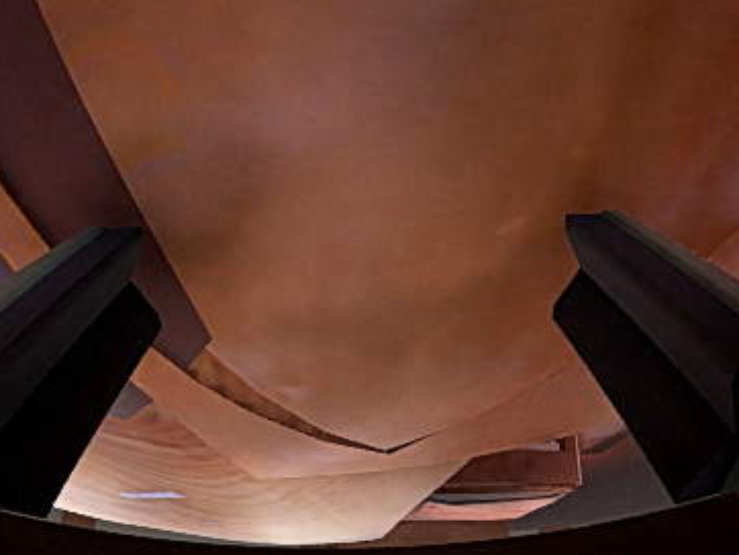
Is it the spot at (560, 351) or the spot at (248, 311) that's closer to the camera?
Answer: spot at (248, 311)
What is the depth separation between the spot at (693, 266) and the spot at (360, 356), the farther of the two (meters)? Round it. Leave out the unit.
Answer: 0.07
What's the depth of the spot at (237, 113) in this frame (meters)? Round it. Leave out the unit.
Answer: 0.07
